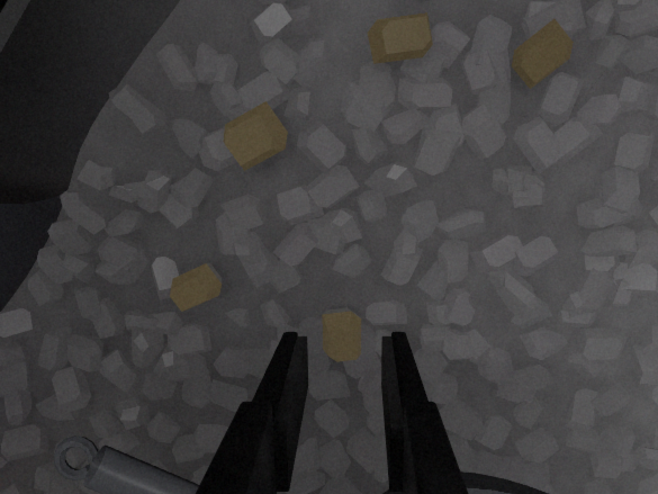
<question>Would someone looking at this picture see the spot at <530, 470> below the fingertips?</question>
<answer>Yep.</answer>
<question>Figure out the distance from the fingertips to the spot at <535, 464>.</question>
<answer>0.087 m.</answer>
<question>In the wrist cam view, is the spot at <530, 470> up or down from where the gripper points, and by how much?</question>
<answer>Down: 0.050 m.</answer>
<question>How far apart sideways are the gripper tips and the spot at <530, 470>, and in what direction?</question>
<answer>Right: 0.066 m.</answer>
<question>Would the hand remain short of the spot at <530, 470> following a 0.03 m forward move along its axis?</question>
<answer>Nope.</answer>
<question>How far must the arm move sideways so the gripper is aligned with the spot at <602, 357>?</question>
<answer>Right: 0.087 m.</answer>
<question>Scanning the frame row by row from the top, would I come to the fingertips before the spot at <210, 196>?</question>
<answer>Nope.</answer>
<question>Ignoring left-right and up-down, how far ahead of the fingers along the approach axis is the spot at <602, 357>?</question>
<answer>0.011 m.</answer>
